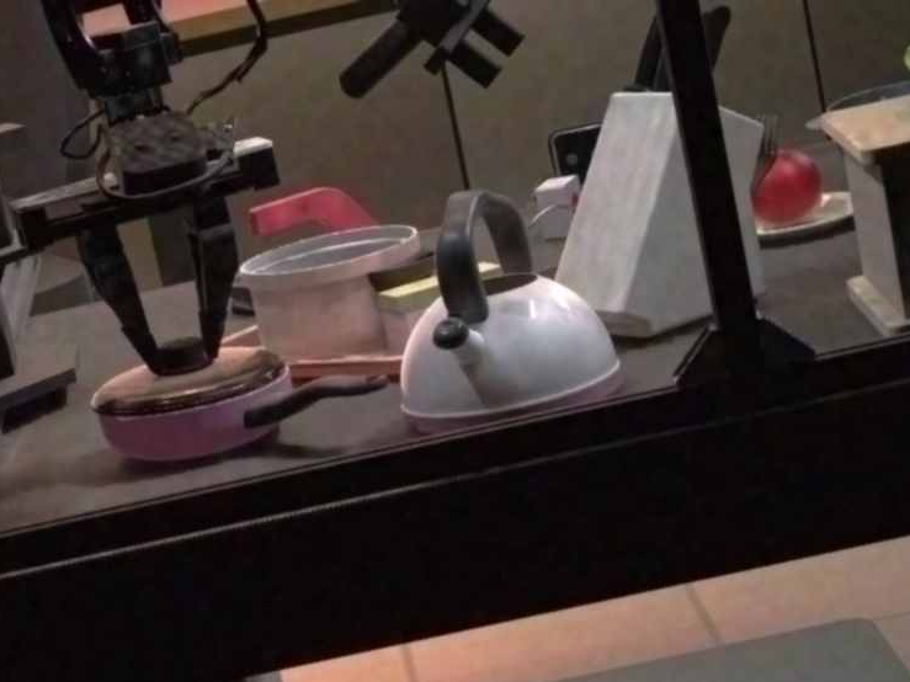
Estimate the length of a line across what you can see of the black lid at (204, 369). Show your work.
Physical span ≈ 10.7 cm
Edges: (96, 391), (278, 355)
Apparent span = √((278 − 96)² + (391 − 355)²) = 186 px
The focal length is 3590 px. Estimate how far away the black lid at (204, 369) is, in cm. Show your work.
Distance from the camera = focal length × physical span ÷ apparent span = 3590 × 10.7 ÷ 186 = 206.5 cm
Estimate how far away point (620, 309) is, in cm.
205.8
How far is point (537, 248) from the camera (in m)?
2.443
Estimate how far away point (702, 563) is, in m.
1.910
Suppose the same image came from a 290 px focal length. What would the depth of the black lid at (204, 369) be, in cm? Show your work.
Distance from the camera = focal length × physical span ÷ apparent span = 290 × 10.7 ÷ 186 = 16.7 cm
